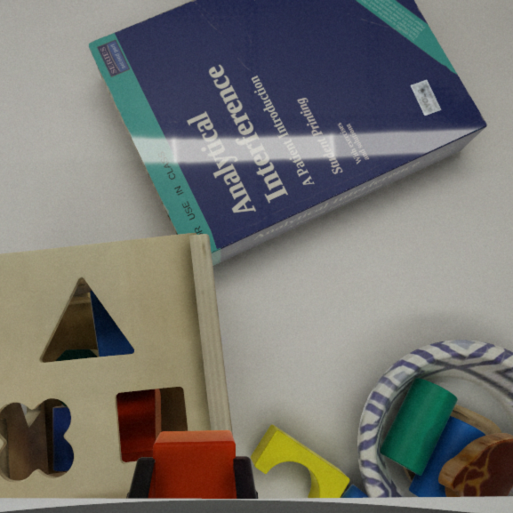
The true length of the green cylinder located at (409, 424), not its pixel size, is 60 mm.
